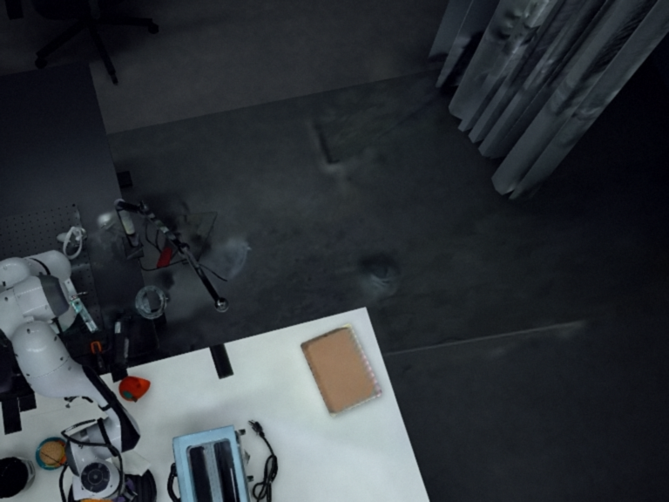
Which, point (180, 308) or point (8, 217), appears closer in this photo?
point (8, 217)

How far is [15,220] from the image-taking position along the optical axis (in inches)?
95.83

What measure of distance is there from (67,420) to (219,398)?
0.48 meters

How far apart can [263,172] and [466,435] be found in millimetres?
1573

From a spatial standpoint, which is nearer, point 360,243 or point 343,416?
point 343,416

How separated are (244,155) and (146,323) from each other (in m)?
1.33

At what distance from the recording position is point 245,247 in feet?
10.81

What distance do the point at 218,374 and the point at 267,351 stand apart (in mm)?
181

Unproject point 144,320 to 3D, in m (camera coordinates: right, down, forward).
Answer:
(-0.653, 0.237, 2.380)

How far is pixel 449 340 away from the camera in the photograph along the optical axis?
326.0cm

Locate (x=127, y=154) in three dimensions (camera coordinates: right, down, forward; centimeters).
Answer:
(-101.0, -47.0, 338.9)

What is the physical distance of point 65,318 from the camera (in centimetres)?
224.1

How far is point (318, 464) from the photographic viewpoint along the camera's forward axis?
2.24 metres

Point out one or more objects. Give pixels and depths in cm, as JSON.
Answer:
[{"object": "red plush fruit", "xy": [127, 388], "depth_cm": 217.8}, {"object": "light blue toaster oven", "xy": [216, 471], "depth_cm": 201.9}, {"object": "brown rectangular slab", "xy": [335, 382], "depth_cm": 233.3}]

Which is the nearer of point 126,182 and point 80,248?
point 80,248

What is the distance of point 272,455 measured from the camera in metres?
2.21

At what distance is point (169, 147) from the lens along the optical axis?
3.43 meters

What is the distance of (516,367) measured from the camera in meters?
3.25
